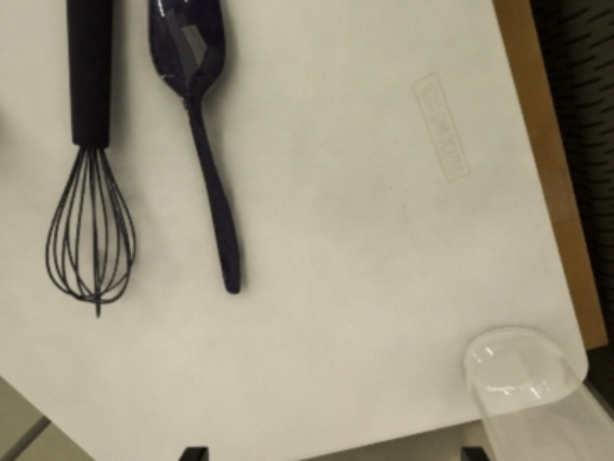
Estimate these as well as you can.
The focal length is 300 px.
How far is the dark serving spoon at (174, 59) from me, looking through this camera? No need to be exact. 0.19 m
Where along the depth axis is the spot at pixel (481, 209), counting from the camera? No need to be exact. 0.22 m
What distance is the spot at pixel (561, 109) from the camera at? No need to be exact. 0.26 m
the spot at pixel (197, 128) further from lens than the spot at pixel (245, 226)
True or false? false
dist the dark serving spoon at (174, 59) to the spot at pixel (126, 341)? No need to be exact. 0.29 m
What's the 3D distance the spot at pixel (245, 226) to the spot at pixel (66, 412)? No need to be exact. 0.36 m
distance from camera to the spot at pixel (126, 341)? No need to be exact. 0.34 m
